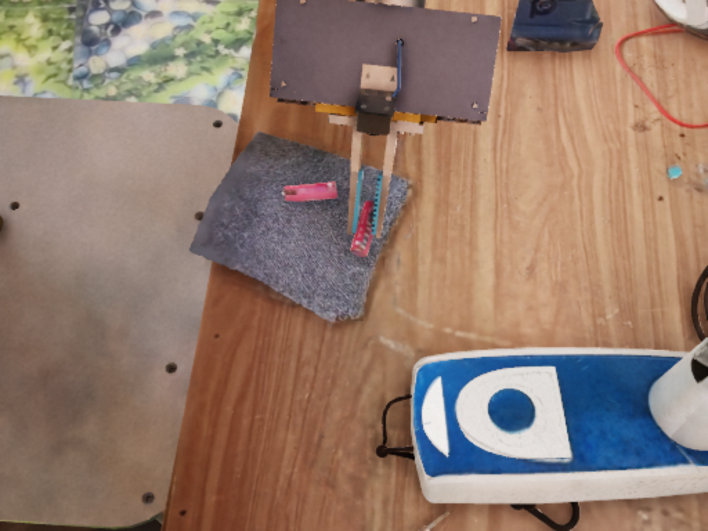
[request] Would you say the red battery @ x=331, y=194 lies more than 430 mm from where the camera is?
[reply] Yes.
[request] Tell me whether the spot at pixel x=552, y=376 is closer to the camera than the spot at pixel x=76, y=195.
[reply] Yes.
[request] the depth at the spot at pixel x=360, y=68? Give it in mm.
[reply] 577 mm.
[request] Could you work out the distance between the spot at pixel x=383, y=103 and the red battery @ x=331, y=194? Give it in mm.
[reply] 133 mm.
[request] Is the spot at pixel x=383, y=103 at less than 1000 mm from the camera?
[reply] Yes.
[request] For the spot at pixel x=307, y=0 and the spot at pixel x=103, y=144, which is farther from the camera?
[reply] The spot at pixel x=103, y=144.
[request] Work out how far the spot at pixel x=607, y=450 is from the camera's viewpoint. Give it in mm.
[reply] 544 mm.
